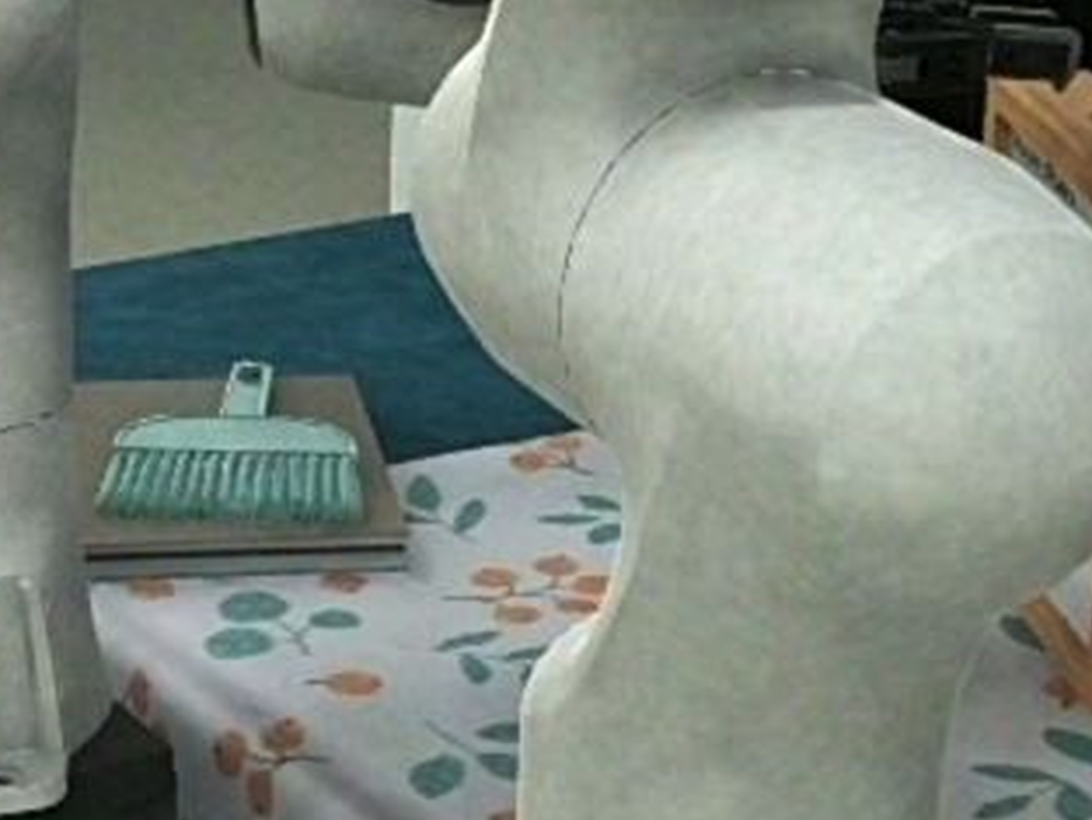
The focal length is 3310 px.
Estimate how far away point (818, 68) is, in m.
0.830
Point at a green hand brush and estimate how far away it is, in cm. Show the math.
Position in the image: (266, 479)
Edge pixels: (116, 443), (354, 443)
Size in pixels = 354 − 116 = 238 px
True size ≈ 11.4 cm
Depth = focal length × true size / size in pixels = 3310 × 11.4 / 238 = 158.5 cm
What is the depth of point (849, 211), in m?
0.742
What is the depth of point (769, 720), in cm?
80.0
